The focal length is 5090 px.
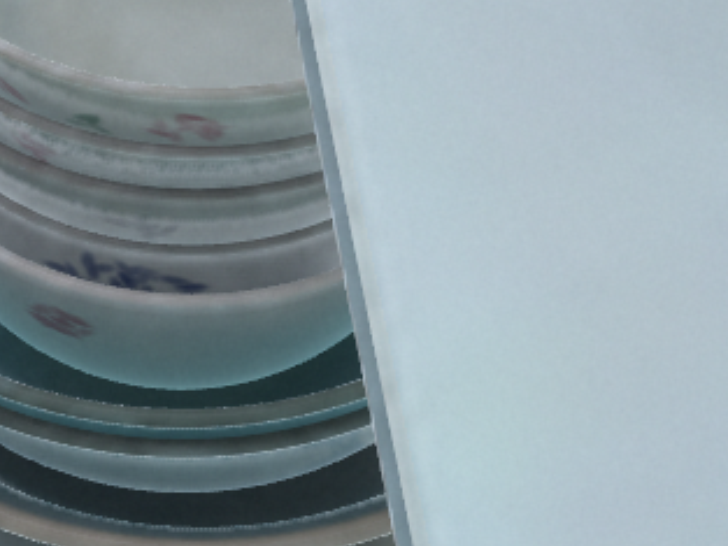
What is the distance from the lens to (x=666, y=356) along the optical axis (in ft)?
2.120

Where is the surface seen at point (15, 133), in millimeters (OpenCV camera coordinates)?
(-59, -23, 858)

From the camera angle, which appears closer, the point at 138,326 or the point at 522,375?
the point at 522,375

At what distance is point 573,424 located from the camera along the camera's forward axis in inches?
25.17

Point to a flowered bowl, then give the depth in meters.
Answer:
(291, 331), 0.896 meters

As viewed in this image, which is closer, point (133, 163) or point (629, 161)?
point (629, 161)

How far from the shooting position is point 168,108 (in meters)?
0.835

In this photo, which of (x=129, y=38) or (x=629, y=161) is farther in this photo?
(x=129, y=38)

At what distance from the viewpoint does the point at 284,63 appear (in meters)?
0.900

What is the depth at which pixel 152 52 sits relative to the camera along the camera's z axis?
901 millimetres

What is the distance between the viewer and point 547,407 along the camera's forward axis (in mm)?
641

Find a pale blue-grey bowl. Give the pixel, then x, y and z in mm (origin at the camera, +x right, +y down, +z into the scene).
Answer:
(150, 470), at (-38, 35, 903)

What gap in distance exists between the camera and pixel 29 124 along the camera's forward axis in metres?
0.848

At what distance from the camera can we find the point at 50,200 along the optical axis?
87.0 centimetres

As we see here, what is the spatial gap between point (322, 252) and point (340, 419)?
30 mm

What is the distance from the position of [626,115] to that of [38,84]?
0.191 m

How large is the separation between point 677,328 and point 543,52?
5.0 centimetres

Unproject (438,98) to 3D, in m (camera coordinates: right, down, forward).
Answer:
(0.010, -0.023, 0.674)

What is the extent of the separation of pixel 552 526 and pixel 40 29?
292 millimetres
